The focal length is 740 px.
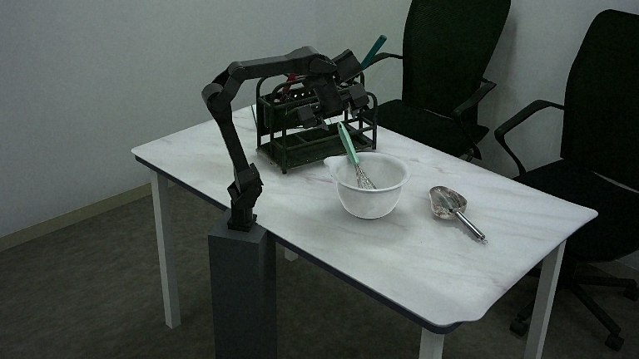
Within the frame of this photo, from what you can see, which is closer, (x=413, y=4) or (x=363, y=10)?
(x=413, y=4)

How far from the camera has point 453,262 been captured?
1836mm

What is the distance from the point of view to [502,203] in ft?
6.872

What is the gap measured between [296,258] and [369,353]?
2.049ft

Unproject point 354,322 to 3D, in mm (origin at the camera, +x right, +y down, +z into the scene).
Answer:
(127, 524, 2710)

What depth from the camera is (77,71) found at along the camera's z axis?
3.011 metres

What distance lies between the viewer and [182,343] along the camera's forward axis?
2591 millimetres

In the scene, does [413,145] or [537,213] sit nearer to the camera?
[537,213]

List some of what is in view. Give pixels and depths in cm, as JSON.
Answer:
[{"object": "teal handled utensil", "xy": [373, 51], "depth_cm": 228.5}, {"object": "silver metal scoop", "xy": [444, 208], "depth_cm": 197.4}, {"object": "whisk", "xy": [343, 130], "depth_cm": 204.9}]

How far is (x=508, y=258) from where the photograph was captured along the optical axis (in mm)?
1857

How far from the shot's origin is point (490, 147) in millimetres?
3257

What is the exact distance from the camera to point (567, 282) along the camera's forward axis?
2.753 metres

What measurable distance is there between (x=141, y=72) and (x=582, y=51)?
181.4 cm

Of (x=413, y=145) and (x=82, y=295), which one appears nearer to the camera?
(x=413, y=145)

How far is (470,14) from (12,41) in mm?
1793

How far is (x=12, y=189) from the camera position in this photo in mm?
3004

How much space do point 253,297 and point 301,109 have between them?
0.523 meters

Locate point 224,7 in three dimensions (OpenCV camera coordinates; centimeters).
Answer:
(-43.9, -79.2, 339.8)
